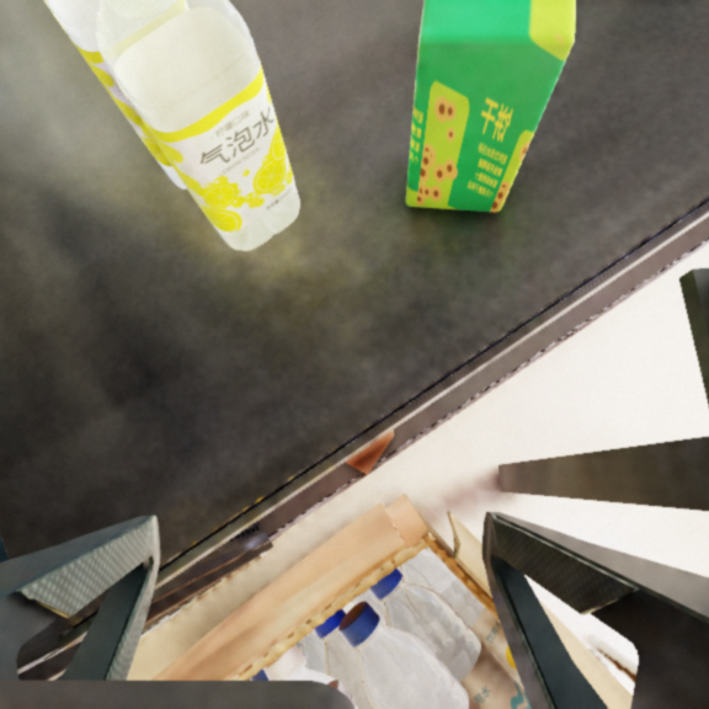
What's the hand-relative offset to the clear bottle located at x=393, y=661 (millimeters)? Answer in JSON. Use signs: + is right and down and forward.
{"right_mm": 55, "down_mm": 218, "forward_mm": 177}
What's the hand-relative offset to the green biscuit box located at x=473, y=110 (millimeters)? Answer in JSON. Use signs: + is right and down and forward.
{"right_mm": 65, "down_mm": -138, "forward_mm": 103}
What's the hand-relative offset to the bottle located at x=208, y=90 (millimeters)? Answer in JSON. Use signs: + is right and down and forward.
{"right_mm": -43, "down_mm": -138, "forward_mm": 78}
What's the hand-relative offset to the point at x=272, y=168 (millimeters)? Answer in JSON. Positive means right and down and forward.
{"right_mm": -24, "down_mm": -120, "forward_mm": 131}
What's the hand-relative offset to the point at x=580, y=257 (millimeters)? Answer in JSON. Use signs: + is right and down and forward.
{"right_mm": 144, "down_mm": -76, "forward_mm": 148}
